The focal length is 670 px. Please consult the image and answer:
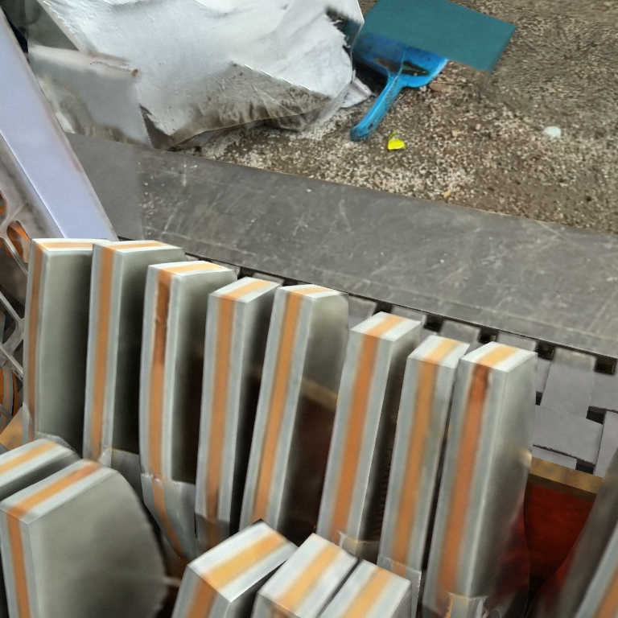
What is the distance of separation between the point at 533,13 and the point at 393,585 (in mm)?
1350

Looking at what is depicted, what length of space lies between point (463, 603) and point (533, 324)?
0.253 metres

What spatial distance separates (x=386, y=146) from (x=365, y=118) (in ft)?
0.193

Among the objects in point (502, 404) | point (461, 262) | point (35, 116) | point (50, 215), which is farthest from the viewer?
point (461, 262)

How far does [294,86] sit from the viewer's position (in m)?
1.046

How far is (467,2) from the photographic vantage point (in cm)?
132.4

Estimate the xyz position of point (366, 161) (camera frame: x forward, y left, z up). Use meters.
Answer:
(1.076, -0.093, 0.239)

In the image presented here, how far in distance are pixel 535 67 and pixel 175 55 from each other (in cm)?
64.3

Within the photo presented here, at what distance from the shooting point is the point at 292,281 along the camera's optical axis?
0.450 m

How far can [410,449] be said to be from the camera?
17.1cm

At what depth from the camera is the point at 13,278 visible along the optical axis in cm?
39.4

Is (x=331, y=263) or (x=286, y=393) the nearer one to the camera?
(x=286, y=393)

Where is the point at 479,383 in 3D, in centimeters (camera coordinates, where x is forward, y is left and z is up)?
(16.1, -4.1, -1.8)

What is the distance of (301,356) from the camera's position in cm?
18.2

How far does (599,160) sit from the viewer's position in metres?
1.007

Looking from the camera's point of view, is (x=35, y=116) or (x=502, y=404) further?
(x=35, y=116)

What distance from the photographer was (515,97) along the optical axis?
3.687ft
